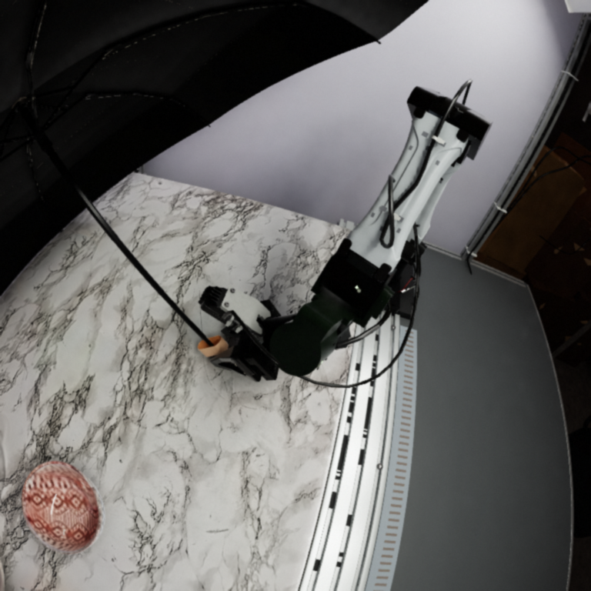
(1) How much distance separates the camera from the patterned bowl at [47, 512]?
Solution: approx. 23.0cm
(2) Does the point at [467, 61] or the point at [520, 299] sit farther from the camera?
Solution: the point at [520, 299]
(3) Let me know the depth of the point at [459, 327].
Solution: approx. 61.2cm
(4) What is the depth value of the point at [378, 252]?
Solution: approx. 32.1cm
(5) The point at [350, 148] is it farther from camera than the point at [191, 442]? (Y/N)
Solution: Y
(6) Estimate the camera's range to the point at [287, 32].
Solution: approx. 33.0cm
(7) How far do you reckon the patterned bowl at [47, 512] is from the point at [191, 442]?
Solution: approx. 24.3cm
